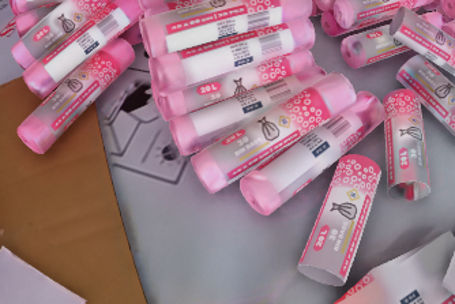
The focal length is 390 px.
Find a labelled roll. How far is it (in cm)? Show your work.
Position in the image: (307, 154)
Endpoints: (302, 136), (326, 169)
Apparent size = √((326 − 302)² + (169 − 136)²) = 41 px
Physical size ≈ 2.7 cm
Distance = focal length × physical size ÷ apparent size = 390 × 2.7 ÷ 41 = 25.7 cm
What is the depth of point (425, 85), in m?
0.286
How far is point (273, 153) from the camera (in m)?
0.253
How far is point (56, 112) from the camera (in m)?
0.267
